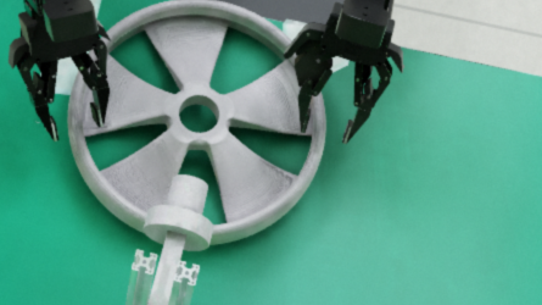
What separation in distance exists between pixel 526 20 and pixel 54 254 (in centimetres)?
132.6

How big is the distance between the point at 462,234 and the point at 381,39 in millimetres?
330

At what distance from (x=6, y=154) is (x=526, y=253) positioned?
0.606 metres

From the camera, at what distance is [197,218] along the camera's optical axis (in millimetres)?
1995

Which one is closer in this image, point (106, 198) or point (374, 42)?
point (374, 42)

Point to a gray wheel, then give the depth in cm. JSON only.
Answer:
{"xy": [272, 190], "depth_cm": 229.5}

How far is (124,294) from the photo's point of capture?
224.6cm

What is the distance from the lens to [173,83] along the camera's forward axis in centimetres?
234.3

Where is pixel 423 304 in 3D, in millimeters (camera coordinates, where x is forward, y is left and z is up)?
(2284, -172, -172)

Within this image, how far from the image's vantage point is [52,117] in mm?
2224

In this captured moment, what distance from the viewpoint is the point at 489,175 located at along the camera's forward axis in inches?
92.53

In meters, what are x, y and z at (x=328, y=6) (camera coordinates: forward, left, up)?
(3.024, -0.086, 0.218)

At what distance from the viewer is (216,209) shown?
2295 millimetres

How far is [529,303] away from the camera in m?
2.300

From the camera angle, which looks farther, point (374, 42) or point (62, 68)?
point (62, 68)

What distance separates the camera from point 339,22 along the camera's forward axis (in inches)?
82.15

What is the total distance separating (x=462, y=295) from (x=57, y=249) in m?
0.460

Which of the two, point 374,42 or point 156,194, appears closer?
point 374,42
